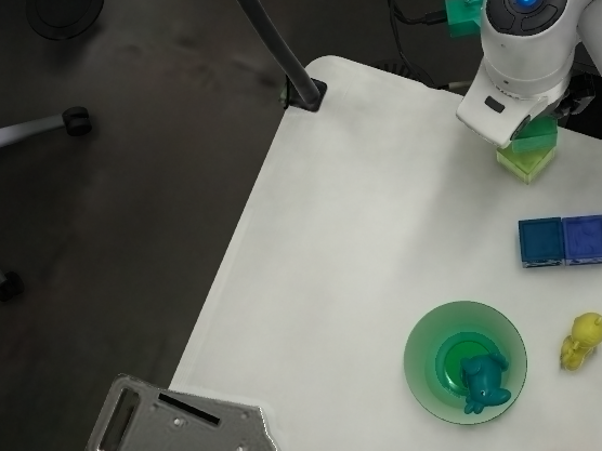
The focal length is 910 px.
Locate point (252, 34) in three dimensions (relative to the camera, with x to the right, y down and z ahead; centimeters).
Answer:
(-10.9, -43.3, 205.0)

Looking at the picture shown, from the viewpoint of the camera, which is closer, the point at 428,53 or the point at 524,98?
the point at 524,98

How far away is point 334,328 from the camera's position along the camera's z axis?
1.243 metres

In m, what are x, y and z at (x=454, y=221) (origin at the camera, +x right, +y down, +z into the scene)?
(0.209, -0.006, 1.231)

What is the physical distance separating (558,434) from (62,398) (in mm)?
1201

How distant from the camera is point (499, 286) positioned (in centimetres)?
119.8

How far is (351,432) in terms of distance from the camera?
120.9 cm

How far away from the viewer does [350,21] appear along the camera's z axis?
1.997 meters

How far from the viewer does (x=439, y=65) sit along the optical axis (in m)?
1.925

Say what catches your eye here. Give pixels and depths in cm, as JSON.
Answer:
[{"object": "blue block", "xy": [539, 250], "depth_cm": 114.4}, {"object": "grey mounting plate", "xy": [177, 445], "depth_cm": 124.7}, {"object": "dark teal toy", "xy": [476, 377], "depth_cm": 112.6}, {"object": "yellow rubber toy animal", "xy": [579, 349], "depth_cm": 111.8}]

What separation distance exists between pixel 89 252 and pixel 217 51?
537 millimetres

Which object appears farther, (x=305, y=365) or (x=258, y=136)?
(x=258, y=136)

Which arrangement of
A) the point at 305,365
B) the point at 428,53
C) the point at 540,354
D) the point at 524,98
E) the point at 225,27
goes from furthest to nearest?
the point at 225,27, the point at 428,53, the point at 305,365, the point at 540,354, the point at 524,98

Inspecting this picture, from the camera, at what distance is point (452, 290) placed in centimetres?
121.3

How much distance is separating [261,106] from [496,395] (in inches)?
42.02

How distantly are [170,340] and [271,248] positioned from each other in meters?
0.736

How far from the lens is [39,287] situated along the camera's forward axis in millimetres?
2056

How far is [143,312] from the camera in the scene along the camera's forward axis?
198.2 centimetres
